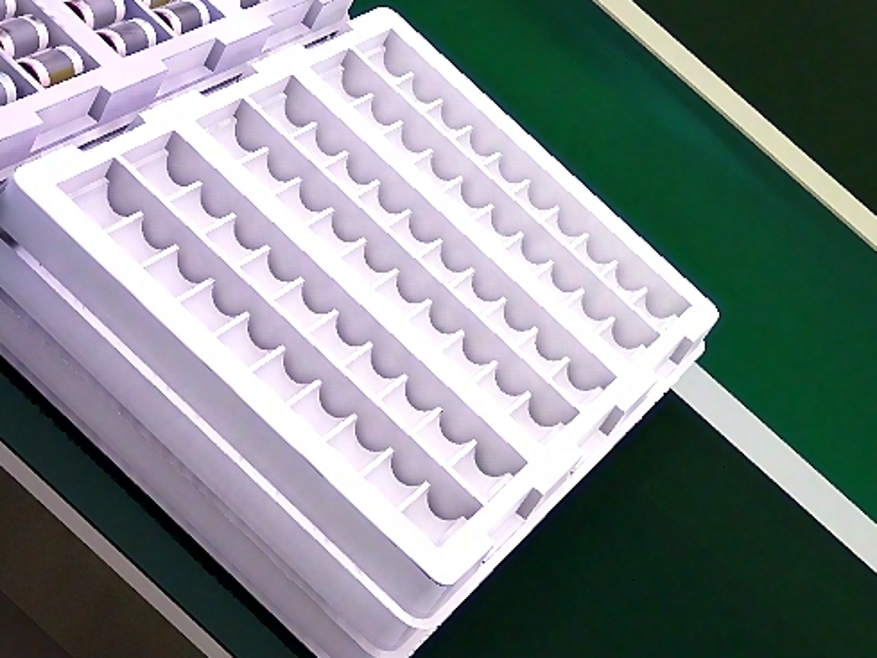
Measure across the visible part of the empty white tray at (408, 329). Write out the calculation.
Physical size ≈ 26.7 cm
Edge pixels: (175, 98), (576, 481)
Apparent size = √((576 − 175)² + (481 − 98)²) = 555 px
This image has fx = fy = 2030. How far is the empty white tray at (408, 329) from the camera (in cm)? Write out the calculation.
Depth = focal length × physical size / apparent size = 2030 × 26.7 / 555 = 97.7 cm
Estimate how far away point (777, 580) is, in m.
1.122
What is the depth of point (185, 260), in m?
0.924
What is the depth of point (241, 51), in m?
1.062
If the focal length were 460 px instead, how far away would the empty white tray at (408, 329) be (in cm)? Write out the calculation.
Depth = focal length × physical size / apparent size = 460 × 26.7 / 555 = 22.1 cm
